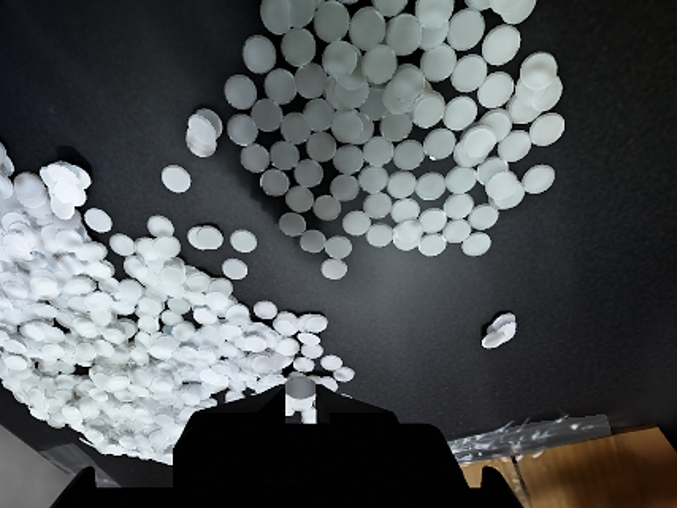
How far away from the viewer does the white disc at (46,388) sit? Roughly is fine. 30 centimeters
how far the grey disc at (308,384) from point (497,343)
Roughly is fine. 15 centimeters
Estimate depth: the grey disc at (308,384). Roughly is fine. 18 centimeters
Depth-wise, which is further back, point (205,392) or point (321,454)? Point (205,392)
